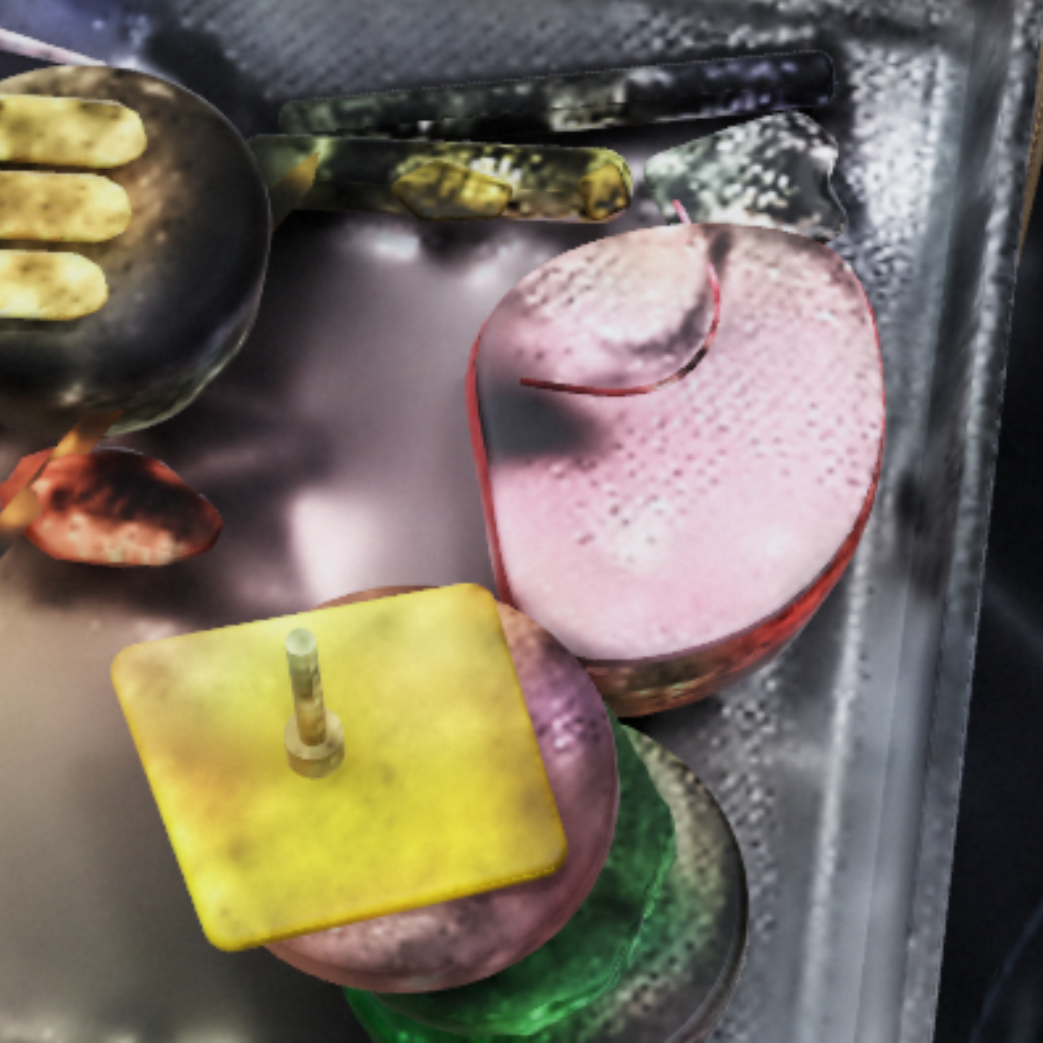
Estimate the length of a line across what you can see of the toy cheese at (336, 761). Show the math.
True span ≈ 7.7 cm
Edges: (158, 804), (530, 715)
Span in the image = √((530 − 158)² + (804 − 715)²) = 382 px
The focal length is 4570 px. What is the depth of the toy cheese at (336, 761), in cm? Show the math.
Depth = focal length × true span / span in the image = 4570 × 7.7 / 382 = 92.1 cm
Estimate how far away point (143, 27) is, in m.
1.073
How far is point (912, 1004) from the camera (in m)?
0.925
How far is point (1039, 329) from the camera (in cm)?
181.3
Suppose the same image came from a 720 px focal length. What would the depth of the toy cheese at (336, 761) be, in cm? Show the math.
Depth = focal length × true span / span in the image = 720 × 7.7 / 382 = 14.5 cm
